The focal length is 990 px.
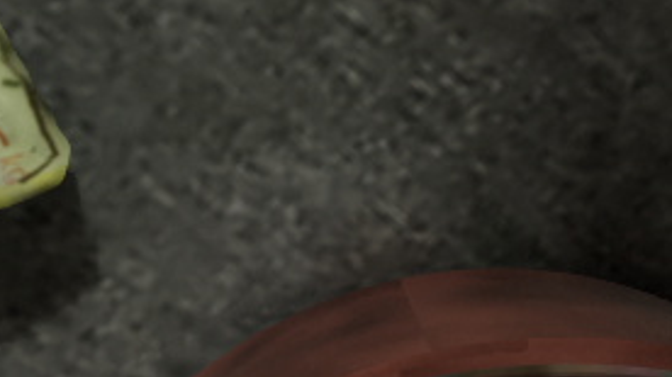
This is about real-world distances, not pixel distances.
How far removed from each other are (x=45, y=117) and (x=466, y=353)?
0.305ft

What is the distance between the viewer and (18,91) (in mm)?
193

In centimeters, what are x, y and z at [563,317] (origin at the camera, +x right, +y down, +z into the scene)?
(4.2, 2.4, 18.2)

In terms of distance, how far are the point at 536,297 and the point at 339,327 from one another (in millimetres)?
41

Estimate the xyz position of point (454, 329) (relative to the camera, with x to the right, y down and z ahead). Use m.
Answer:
(0.021, 0.026, 0.178)

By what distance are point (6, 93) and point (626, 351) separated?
0.403 feet

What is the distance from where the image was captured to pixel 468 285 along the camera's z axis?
0.214m

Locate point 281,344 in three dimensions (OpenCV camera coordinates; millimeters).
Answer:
(-12, 33, 209)

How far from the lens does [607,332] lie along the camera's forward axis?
17.3 centimetres

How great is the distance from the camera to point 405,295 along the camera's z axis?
0.701ft

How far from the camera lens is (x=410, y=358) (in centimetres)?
16.4

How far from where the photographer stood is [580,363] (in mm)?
159

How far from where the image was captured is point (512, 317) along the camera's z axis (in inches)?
7.19

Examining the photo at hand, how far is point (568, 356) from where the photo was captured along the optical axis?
0.161m

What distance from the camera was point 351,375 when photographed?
0.164 meters

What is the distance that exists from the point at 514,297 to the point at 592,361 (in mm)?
41
